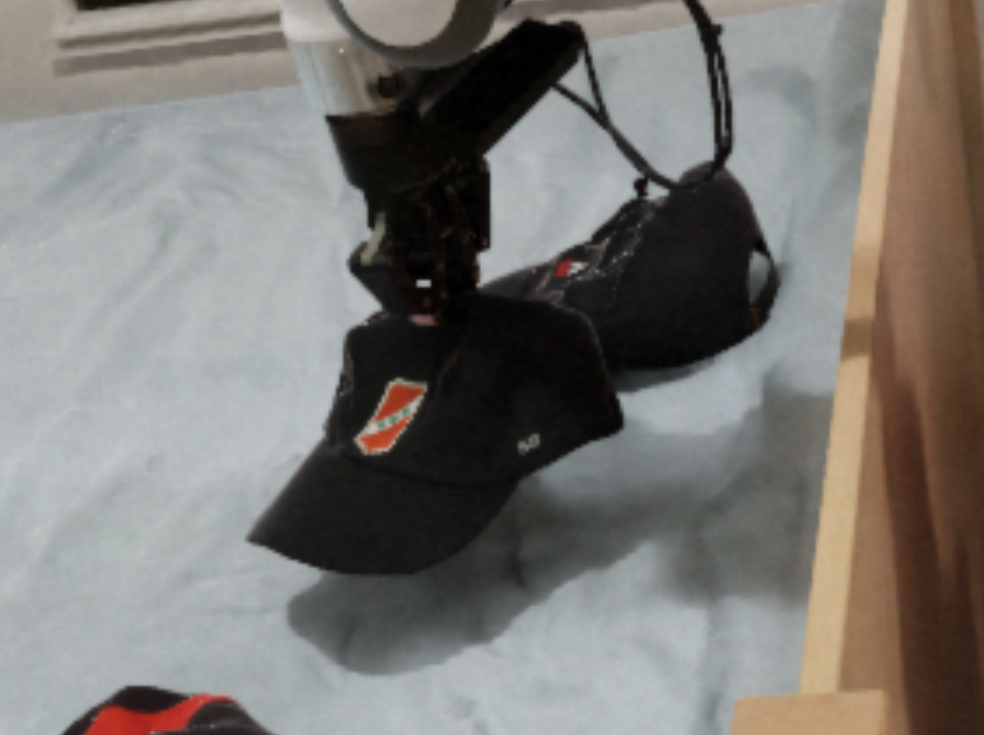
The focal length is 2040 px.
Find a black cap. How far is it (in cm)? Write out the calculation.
Pixel: (474, 407)
Edges: (263, 545), (576, 311)
Size in the image = sqrt((576 - 263)**2 + (545 - 311)**2) = 391 px
True size ~ 24.5 cm
Distance = focal length * true size / size in the image = 2040 * 24.5 / 391 = 127.8 cm
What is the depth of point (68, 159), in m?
2.138
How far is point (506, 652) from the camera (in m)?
1.224
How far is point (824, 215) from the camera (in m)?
1.668
